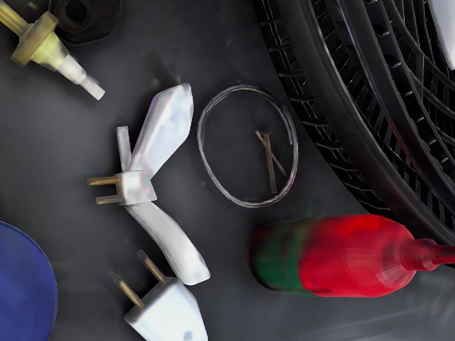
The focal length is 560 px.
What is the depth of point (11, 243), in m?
0.225
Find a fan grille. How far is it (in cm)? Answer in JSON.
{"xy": [315, 67], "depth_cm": 27.7}
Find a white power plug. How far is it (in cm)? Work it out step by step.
Pixel: (173, 328)
Edge pixels: (142, 336), (187, 288)
Size in pixels = √((187 - 142)² + (336 - 288)²) = 66 px
Real size ≈ 3.4 cm
Depth = focal length · real size / size in pixels = 560 · 3.4 / 66 = 28.8 cm
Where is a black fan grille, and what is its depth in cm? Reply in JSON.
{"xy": [367, 17], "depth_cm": 23.0}
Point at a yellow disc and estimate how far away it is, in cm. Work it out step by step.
Pixel: (39, 34)
Edge pixels: (11, 59), (54, 32)
Size in pixels = √((54 - 11)² + (59 - 32)²) = 51 px
Real size ≈ 2.4 cm
Depth = focal length · real size / size in pixels = 560 · 2.4 / 51 = 26.4 cm
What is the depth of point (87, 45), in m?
0.295
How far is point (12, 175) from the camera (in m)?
0.273
